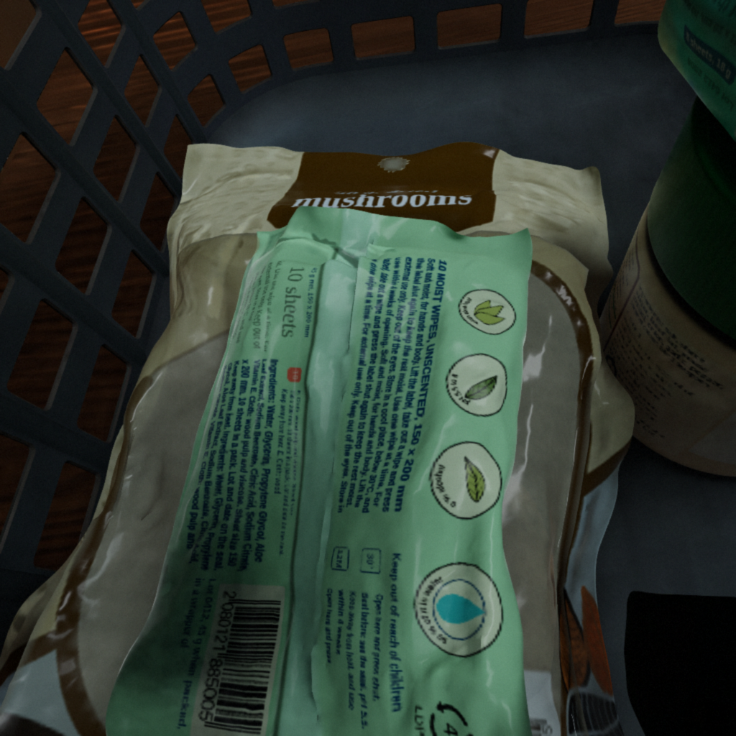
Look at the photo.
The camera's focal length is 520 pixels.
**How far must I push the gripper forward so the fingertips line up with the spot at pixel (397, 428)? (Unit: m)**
Roughly 0.031 m.

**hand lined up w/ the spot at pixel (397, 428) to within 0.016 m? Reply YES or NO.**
NO.

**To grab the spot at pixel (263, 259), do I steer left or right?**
Left.

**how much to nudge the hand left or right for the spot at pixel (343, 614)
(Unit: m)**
0.005 m to the right.

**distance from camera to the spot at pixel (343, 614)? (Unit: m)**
Roughly 0.096 m.

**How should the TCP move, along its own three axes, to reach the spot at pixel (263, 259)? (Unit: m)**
0.017 m to the left; 0.065 m up; 0.058 m forward.

